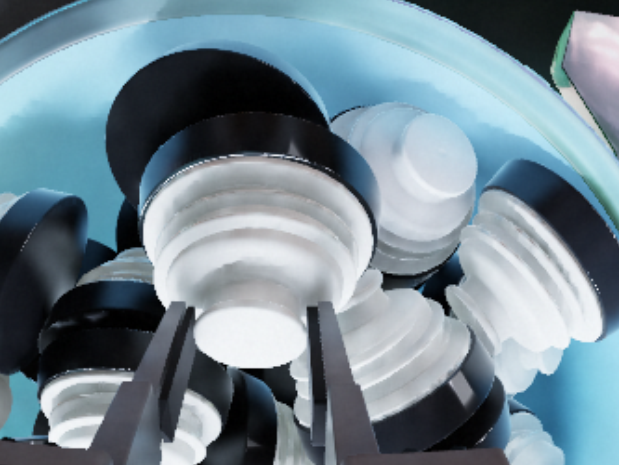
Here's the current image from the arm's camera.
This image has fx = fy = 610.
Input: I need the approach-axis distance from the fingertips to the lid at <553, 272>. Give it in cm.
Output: Approximately 2.3 cm
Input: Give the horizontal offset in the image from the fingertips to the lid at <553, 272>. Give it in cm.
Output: Right 9.7 cm
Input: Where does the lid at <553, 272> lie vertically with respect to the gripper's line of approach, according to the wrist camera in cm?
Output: Up 0.5 cm
